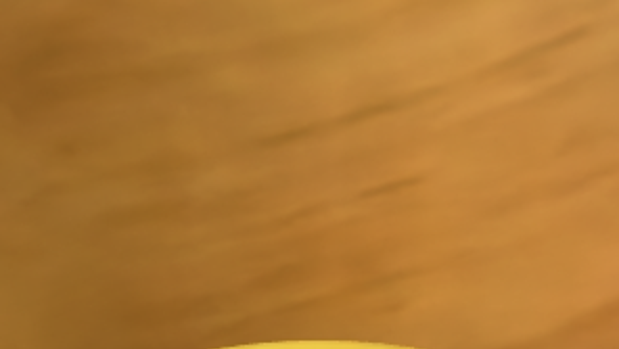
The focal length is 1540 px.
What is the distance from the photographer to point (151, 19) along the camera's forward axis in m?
0.158

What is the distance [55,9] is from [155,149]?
19 millimetres

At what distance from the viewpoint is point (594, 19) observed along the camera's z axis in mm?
159

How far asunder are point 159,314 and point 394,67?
0.040 meters

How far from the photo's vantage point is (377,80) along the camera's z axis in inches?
6.36

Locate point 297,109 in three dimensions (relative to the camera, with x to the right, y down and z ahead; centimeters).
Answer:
(-0.1, -0.7, 16.3)

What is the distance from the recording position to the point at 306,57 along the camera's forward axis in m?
0.160

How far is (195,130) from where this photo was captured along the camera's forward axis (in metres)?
0.164

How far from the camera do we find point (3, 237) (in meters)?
0.170

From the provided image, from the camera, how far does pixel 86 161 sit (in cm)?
16.5

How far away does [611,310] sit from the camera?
175mm

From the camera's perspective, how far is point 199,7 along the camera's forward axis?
157 millimetres

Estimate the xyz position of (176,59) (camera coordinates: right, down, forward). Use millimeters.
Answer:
(-14, -12, 160)

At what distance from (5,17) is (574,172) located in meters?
0.063

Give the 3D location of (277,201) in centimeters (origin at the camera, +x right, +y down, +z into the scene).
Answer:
(-0.4, 0.3, 16.8)

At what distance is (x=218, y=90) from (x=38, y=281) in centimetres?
3.1
